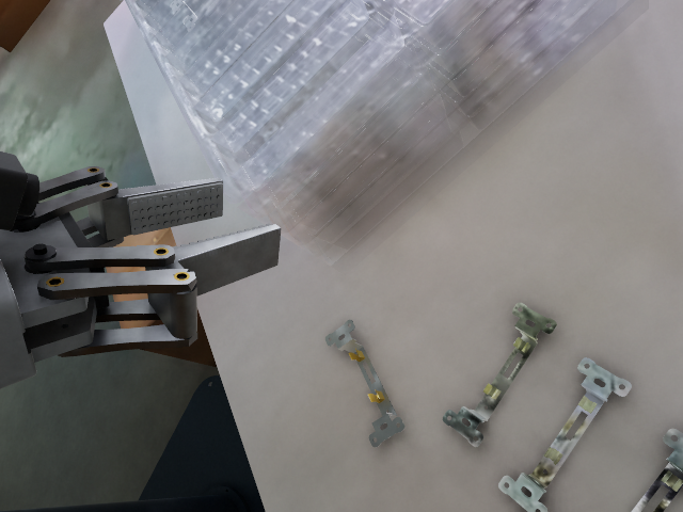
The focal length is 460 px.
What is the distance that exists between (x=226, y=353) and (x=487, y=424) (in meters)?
0.278

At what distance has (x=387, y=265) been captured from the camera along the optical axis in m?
0.431

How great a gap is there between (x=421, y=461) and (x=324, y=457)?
8.7cm

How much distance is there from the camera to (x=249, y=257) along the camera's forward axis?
0.755ft

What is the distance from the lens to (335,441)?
1.299 feet

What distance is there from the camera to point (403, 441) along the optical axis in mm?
366

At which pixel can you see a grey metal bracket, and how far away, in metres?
(380, 390), 0.389 metres

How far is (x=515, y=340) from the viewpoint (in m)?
0.335

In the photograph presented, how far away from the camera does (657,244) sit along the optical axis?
324 millimetres

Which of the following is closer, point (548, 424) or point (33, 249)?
point (33, 249)

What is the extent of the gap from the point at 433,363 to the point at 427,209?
0.141 metres

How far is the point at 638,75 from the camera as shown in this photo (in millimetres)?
373

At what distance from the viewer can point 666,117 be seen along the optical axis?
0.351 metres

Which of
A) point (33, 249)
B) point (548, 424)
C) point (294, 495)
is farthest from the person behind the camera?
point (294, 495)

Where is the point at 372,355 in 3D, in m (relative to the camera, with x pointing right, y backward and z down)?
(0.028, -0.406, 0.087)

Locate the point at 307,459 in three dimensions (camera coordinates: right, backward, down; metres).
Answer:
(-0.029, -0.403, 0.177)

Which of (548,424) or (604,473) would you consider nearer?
(604,473)

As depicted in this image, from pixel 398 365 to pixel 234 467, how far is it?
2.553 feet

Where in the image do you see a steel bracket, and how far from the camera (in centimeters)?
[674, 476], 27.4 centimeters
